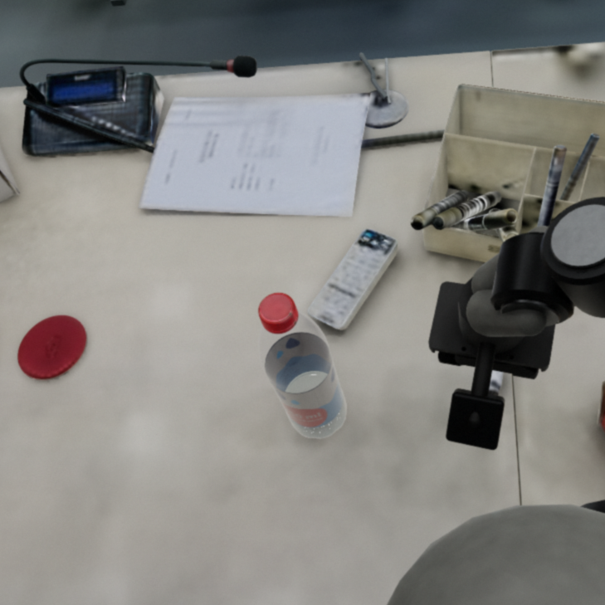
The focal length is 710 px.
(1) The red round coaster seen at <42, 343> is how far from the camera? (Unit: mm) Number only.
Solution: 893
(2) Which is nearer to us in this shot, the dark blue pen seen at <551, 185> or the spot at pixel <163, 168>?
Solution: dark blue pen seen at <551, 185>
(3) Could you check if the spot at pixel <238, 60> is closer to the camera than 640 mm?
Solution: no
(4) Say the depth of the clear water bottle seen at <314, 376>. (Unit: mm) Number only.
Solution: 642
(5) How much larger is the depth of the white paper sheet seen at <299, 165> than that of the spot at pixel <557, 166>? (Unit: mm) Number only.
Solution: 217
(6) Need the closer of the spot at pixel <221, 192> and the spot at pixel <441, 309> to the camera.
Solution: spot at pixel <441, 309>
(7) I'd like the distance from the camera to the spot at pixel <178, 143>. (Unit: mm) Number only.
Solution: 1012
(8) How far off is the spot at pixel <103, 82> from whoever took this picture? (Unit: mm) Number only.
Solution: 1053
